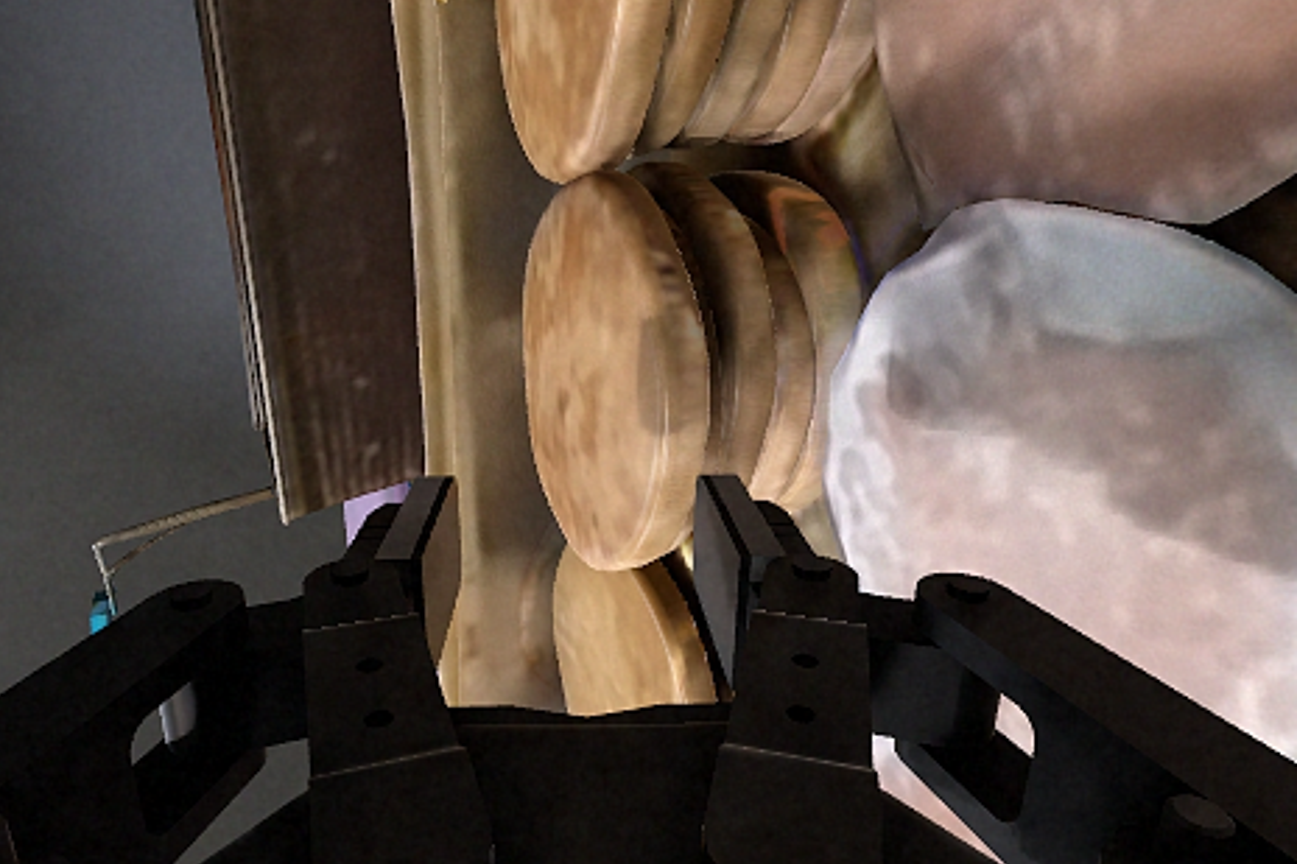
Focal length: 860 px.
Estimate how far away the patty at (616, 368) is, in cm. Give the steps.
Real span ≈ 9.3 cm
Edge pixels: (603, 170), (630, 567)
Apparent span = √((630 − 603)² + (567 − 170)²) = 398 px
Depth = focal length × real span ÷ apparent span = 860 × 9.3 ÷ 398 = 20.1 cm
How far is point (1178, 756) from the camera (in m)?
0.08
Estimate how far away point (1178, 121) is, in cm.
13.1
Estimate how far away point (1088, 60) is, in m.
0.14
